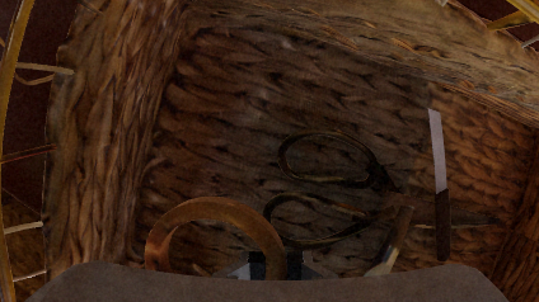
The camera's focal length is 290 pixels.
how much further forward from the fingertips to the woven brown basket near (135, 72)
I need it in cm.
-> 0.7 cm
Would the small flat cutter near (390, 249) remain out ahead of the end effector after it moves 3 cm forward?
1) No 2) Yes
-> 2
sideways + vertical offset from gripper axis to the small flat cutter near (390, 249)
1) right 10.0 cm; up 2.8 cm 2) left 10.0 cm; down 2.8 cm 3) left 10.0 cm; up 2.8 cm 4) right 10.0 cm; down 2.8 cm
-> 4
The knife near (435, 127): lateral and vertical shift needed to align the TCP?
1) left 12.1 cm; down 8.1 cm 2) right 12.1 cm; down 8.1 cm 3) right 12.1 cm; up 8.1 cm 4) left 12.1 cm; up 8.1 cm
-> 3
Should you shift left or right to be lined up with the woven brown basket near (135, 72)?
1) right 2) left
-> 2
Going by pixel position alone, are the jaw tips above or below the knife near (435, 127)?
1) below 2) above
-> 1
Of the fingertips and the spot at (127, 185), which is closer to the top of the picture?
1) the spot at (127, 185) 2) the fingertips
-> 1
